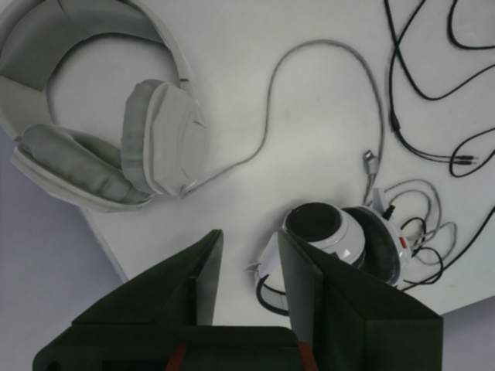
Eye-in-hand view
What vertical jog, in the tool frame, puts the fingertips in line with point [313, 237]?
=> Down 11 millimeters
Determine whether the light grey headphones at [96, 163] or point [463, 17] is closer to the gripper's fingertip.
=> The light grey headphones at [96, 163]
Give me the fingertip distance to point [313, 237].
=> 88 millimeters
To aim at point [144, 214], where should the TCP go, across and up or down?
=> Left 150 millimeters, then up 4 millimeters
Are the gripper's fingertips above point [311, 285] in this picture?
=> Yes
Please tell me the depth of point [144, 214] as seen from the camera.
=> 220 millimeters
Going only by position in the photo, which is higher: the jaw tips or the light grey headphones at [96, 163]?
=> The light grey headphones at [96, 163]
